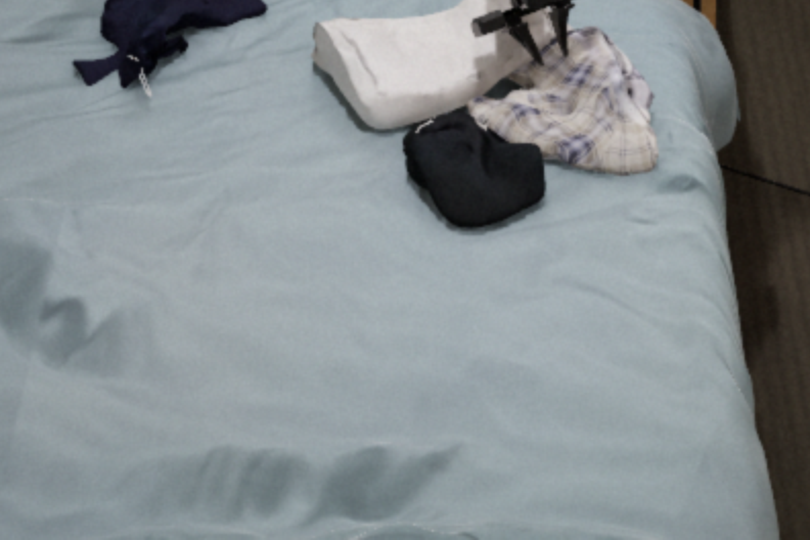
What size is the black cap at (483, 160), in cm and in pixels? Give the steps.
Physical size: about 15.0 cm
Edge pixels: (425, 190), (519, 143)
Apparent size = sqrt((519 - 425)^2 + (190 - 143)^2) = 105 px
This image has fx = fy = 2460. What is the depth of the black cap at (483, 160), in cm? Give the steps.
Distance = focal length * physical size / apparent size = 2460 * 15.0 / 105 = 351.4 cm
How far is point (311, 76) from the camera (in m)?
3.760
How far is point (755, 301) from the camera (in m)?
4.600
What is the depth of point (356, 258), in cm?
338.1
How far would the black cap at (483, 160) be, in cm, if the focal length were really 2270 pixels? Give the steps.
Distance = focal length * physical size / apparent size = 2270 * 15.0 / 105 = 324.3 cm
